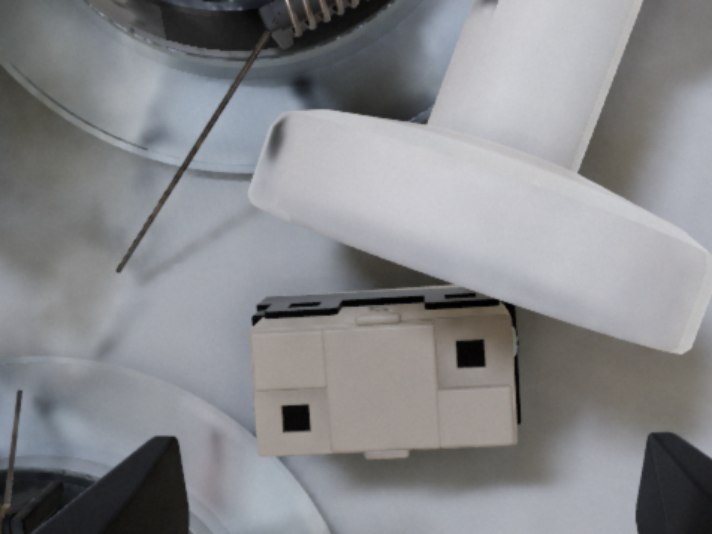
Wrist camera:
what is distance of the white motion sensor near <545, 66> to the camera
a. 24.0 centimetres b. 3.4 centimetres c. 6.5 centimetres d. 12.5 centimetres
d
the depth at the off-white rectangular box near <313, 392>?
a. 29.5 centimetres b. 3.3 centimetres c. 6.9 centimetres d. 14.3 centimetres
d
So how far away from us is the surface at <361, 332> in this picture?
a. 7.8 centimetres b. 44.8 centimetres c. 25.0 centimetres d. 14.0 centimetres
d
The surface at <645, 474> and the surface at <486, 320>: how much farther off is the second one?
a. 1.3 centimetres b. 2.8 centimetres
b
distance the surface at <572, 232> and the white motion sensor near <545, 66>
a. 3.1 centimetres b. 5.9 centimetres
a
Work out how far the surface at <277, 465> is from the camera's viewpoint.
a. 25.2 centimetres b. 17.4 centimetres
b
